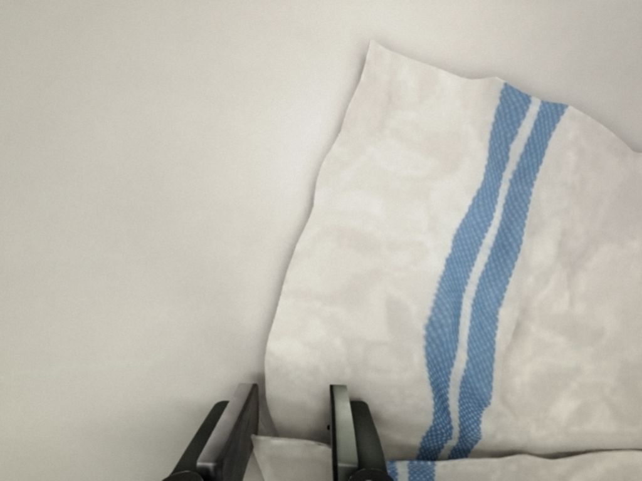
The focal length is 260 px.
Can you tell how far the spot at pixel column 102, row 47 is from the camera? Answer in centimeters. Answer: The depth is 10.8 cm.
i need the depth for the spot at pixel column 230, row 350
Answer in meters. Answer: 0.114 m, roughly.
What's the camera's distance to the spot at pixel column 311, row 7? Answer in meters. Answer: Roughly 0.109 m.
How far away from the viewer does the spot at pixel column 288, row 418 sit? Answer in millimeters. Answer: Roughly 101 mm from the viewpoint.
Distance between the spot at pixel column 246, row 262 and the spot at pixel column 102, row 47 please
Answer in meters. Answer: That's roughly 0.105 m.
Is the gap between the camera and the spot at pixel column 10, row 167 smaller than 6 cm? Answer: no
